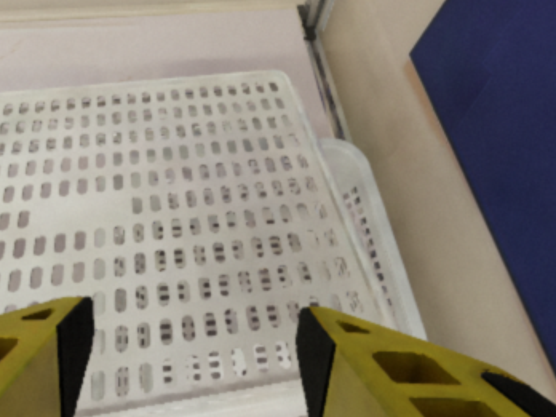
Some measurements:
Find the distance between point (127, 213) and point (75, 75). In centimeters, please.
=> Around 42.4 cm
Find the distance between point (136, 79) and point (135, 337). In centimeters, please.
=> Around 45.0 cm
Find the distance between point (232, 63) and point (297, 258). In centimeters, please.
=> Around 43.9 cm
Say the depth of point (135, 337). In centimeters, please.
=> Around 16.1 cm
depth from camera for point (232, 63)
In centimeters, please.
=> Around 55.0 cm
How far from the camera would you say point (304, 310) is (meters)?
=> Around 0.095 m
